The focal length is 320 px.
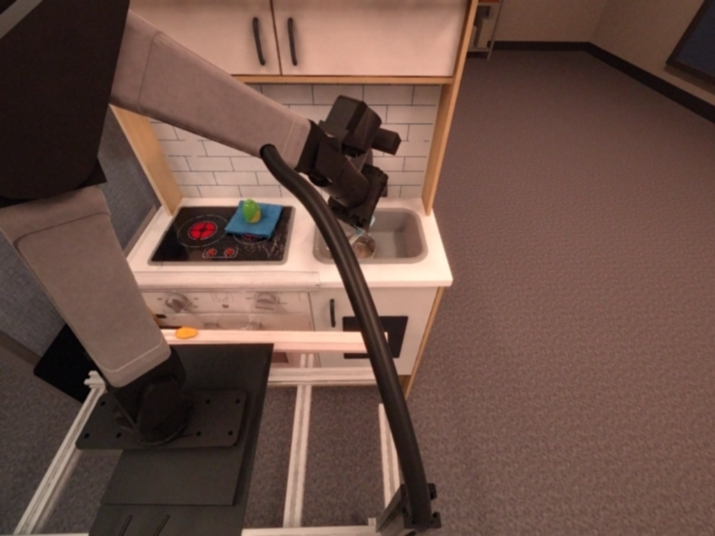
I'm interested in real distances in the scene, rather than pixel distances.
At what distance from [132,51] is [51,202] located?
105 millimetres

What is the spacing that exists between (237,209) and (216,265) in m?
0.172

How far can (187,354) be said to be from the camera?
49.6 cm

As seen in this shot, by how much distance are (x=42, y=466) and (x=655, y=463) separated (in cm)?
184.9

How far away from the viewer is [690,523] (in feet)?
2.909

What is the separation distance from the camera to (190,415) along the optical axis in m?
0.424

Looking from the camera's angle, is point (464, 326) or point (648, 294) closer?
point (464, 326)

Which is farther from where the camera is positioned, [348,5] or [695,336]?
[695,336]

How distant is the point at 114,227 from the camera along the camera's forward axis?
0.736 meters

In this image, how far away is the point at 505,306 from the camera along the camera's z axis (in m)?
1.379

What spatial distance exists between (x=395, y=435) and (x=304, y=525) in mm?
954

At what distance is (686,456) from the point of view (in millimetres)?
1000

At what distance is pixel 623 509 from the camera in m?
0.907

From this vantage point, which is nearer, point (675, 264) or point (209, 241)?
point (209, 241)

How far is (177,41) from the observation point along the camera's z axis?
513 millimetres

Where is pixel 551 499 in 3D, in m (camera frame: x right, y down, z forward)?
(0.556, 0.661, 0.920)

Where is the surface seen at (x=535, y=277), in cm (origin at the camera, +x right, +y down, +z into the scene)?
(82.5, 4.4, 149.5)
